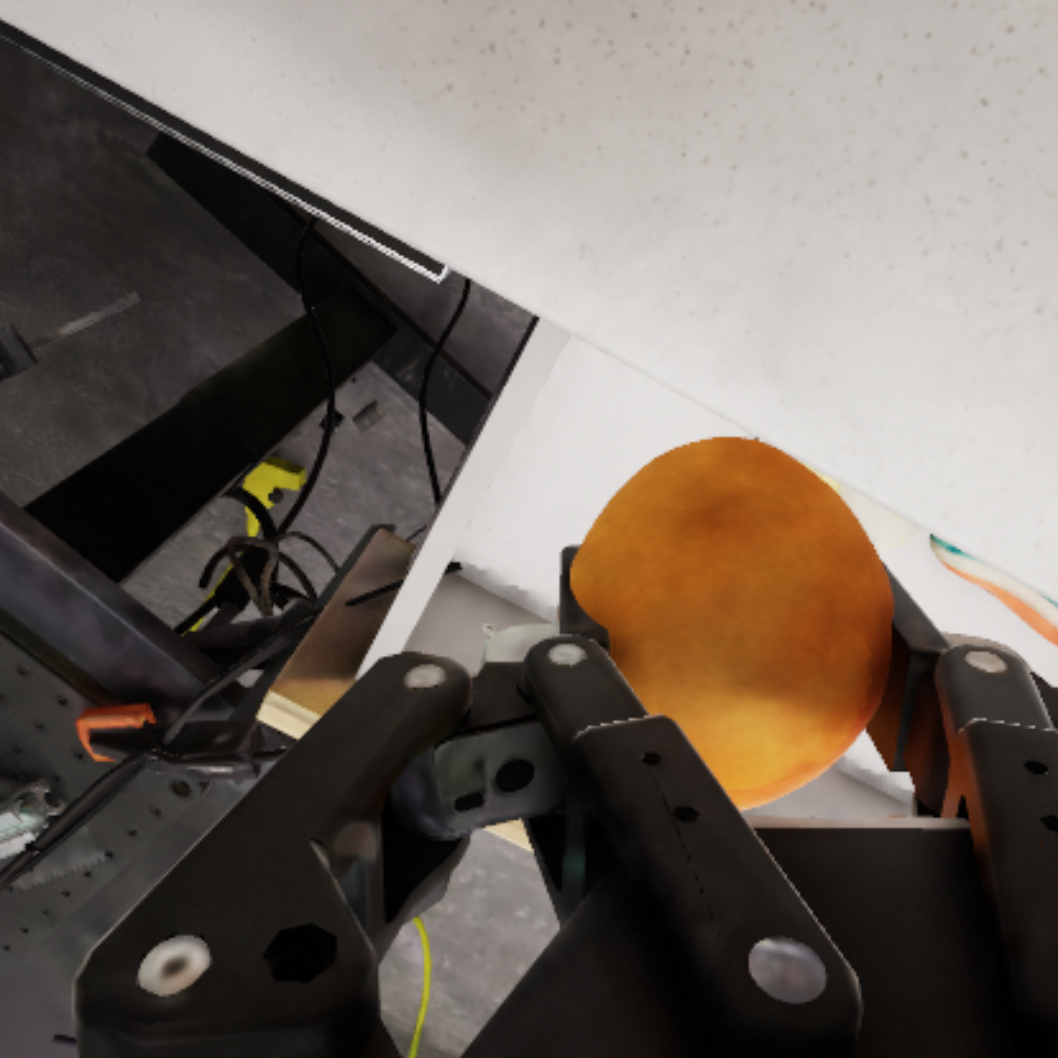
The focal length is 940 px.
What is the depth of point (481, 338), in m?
1.203
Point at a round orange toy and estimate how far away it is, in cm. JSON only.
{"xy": [681, 581], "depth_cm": 13.4}
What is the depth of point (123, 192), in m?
1.181
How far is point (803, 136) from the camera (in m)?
0.247
